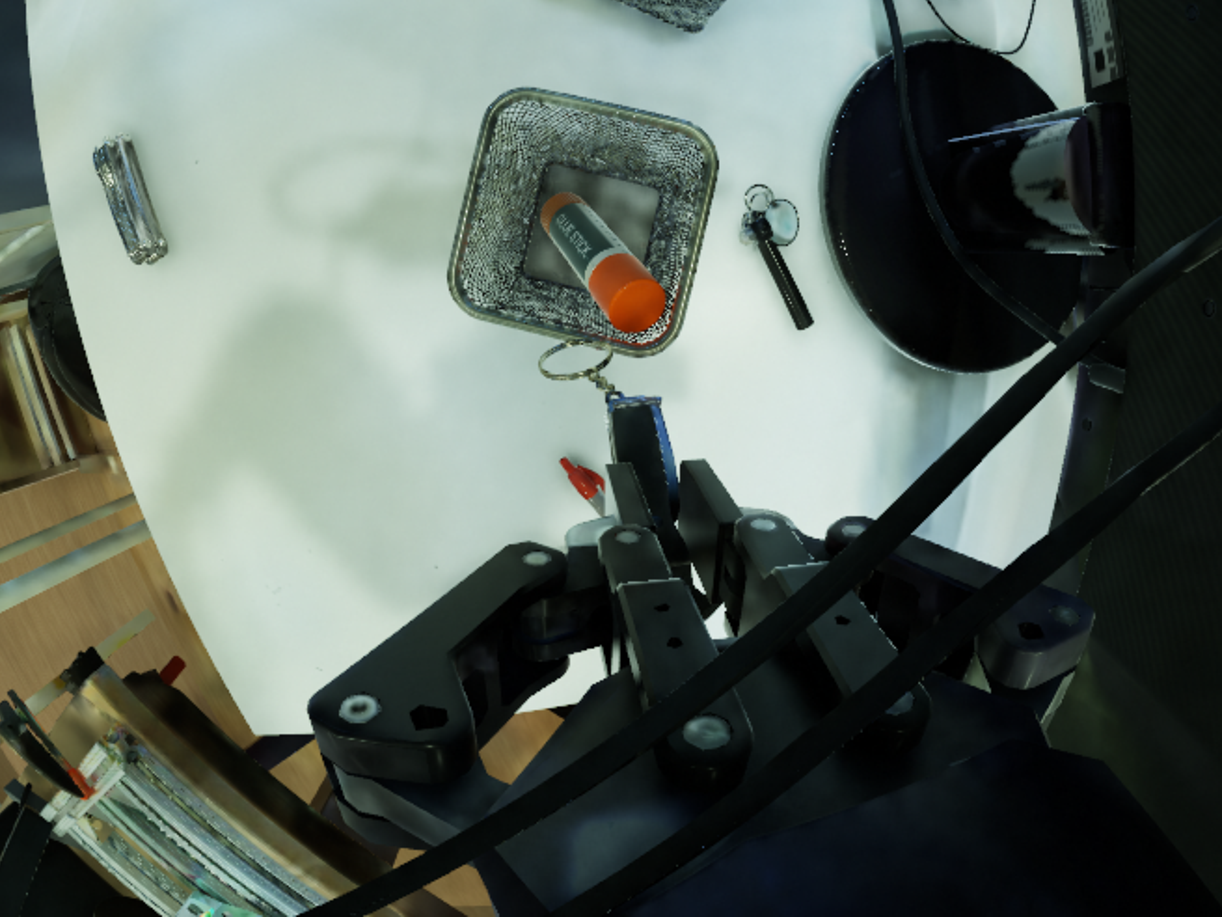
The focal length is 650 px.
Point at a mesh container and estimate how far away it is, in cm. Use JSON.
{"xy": [600, 191], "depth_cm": 35.4}
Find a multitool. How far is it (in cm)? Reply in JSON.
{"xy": [116, 181], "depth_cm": 36.0}
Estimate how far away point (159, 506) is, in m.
0.43
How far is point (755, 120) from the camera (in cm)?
33.7
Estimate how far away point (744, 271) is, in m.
0.35
